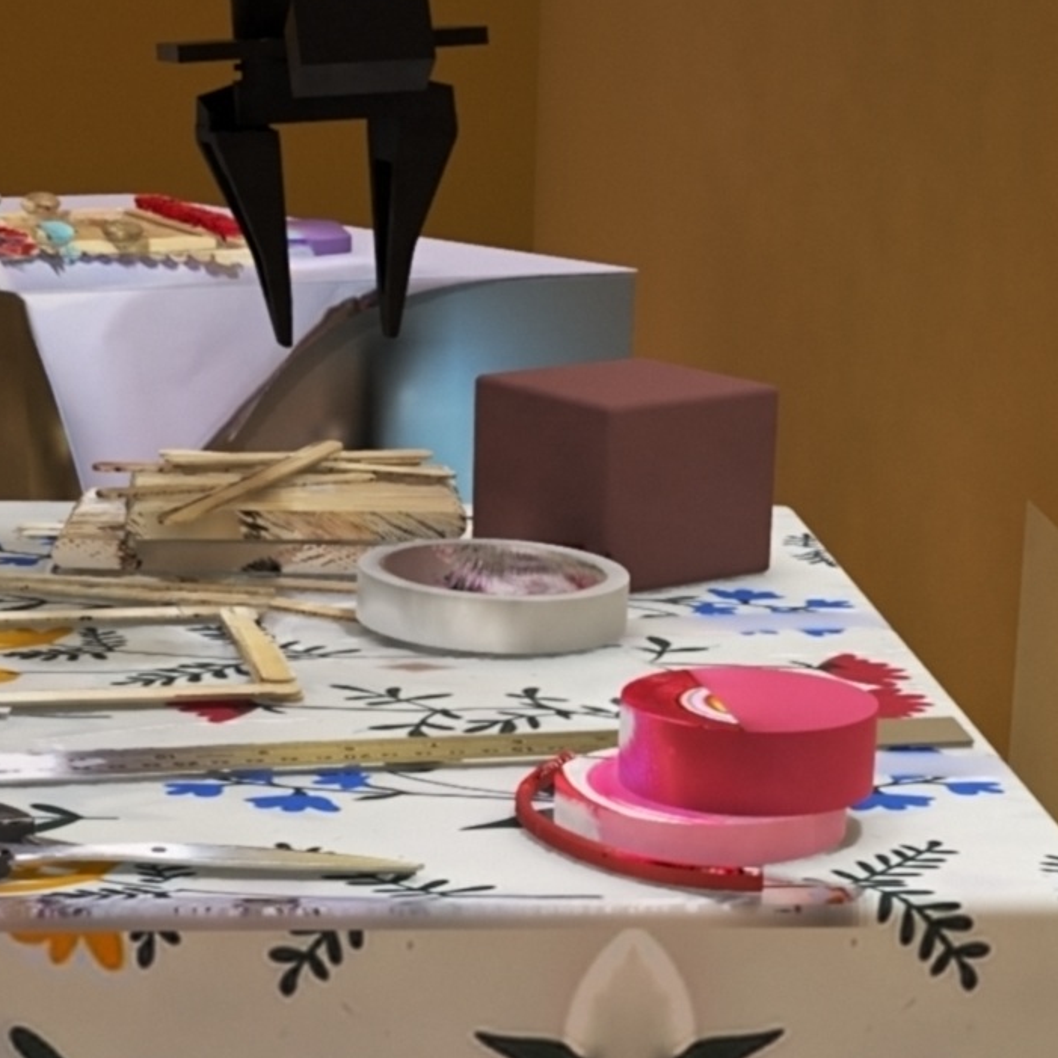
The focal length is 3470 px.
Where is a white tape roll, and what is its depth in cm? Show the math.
Location: (485, 575)
Edges: (356, 588), (627, 603)
Size in the image = √((627 - 356)² + (603 - 588)²) = 271 px
Physical size ≈ 9.2 cm
Distance from the camera = focal length × physical size / size in the image = 3470 × 9.2 / 271 = 117.8 cm
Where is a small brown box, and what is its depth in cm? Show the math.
Location: (678, 479)
Edges: (472, 472), (773, 479)
Size in the image = √((773 - 472)² + (479 - 472)²) = 301 px
Physical size ≈ 11.1 cm
Distance from the camera = focal length × physical size / size in the image = 3470 × 11.1 / 301 = 128.0 cm
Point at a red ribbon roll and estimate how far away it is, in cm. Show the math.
Location: (692, 726)
Edges: (618, 736), (875, 747)
Size in the image = √((875 - 618)² + (747 - 736)²) = 257 px
Physical size ≈ 7.1 cm
Distance from the camera = focal length × physical size / size in the image = 3470 × 7.1 / 257 = 95.9 cm
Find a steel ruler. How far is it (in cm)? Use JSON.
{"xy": [41, 764], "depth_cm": 101.2}
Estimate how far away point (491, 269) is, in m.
1.613
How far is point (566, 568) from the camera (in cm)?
122.8
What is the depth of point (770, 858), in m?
0.943
